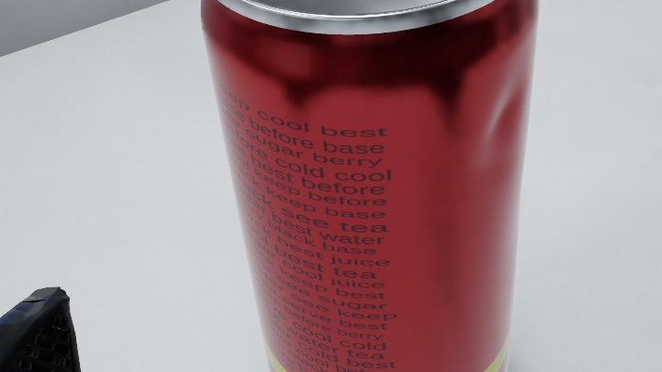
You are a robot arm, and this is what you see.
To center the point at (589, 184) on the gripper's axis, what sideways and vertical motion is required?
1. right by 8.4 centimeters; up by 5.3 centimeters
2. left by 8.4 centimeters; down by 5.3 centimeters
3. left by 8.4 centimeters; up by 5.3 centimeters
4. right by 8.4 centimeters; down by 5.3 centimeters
4. right by 8.4 centimeters; down by 5.3 centimeters
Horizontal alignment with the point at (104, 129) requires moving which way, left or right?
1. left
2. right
1. left
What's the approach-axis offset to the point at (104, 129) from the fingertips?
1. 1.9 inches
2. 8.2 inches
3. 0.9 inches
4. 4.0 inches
2. 8.2 inches
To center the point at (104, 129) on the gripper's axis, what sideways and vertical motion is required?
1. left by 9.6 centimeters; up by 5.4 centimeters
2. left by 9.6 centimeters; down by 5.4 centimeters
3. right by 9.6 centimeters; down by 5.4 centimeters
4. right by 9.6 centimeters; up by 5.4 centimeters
2. left by 9.6 centimeters; down by 5.4 centimeters
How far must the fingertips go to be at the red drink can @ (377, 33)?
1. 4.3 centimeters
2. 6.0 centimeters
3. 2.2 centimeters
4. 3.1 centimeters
1. 4.3 centimeters
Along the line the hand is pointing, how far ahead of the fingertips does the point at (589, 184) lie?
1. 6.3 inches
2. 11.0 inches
1. 6.3 inches
